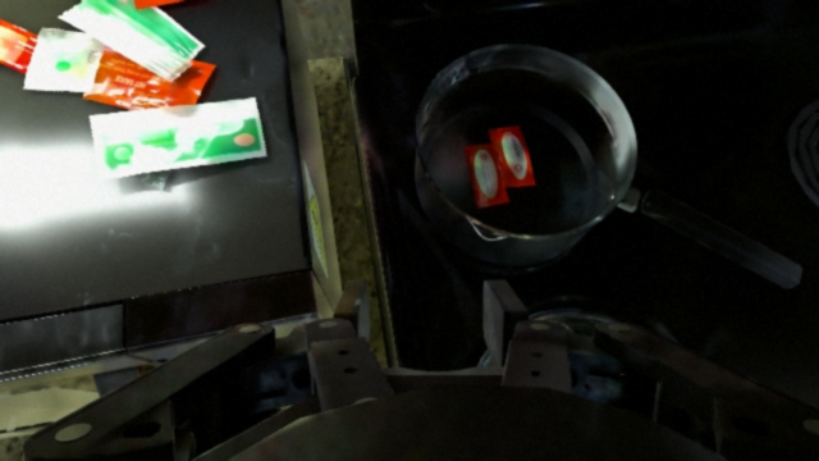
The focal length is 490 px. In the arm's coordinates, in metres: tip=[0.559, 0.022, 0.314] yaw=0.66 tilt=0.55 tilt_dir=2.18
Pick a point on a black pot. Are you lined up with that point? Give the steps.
Black pot: pixel (479, 99)
Going straight down, the gripper lands at: (405, 377)
Gap right in the picture ≈ 0.080 m
Gap up in the picture ≈ 0.299 m
Picture right, in the arm's axes = (cos(yaw), sin(yaw)) = (cos(0.66), sin(0.66)) = (0.790, 0.613)
Picture up, in the arm's axes = (-sin(yaw), cos(yaw)) = (-0.613, 0.790)
Move = gap right * picture right + gap up * picture up = 0.080 * (0.790, 0.613) + 0.299 * (-0.613, 0.790) = (-0.120, 0.285) m
Goal = tip + move = (0.559, 0.022) + (-0.120, 0.285) = (0.439, 0.307) m
Length of the move = sqrt((-0.120)^2 + 0.285^2) = 0.309 m
Lined up (within 0.02 m)? 0.309 >= 0.02, so no
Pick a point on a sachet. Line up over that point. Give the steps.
Sachet: pixel (486, 195)
Going straight down, the gripper lands at: (405, 377)
Gap right in the picture ≈ 0.084 m
Gap up in the picture ≈ 0.183 m
Picture right, in the arm's axes = (cos(yaw), sin(yaw)) = (cos(0.66), sin(0.66)) = (0.790, 0.613)
Picture up, in the arm's axes = (-sin(yaw), cos(yaw)) = (-0.613, 0.790)
Move = gap right * picture right + gap up * picture up = 0.084 * (0.790, 0.613) + 0.183 * (-0.613, 0.790) = (-0.046, 0.196) m
Goal = tip + move = (0.559, 0.022) + (-0.046, 0.196) = (0.513, 0.218) m
Length of the move = sqrt((-0.046)^2 + 0.196^2) = 0.201 m
Lined up to begin with (within 0.02 m)? 0.201 >= 0.02, so no
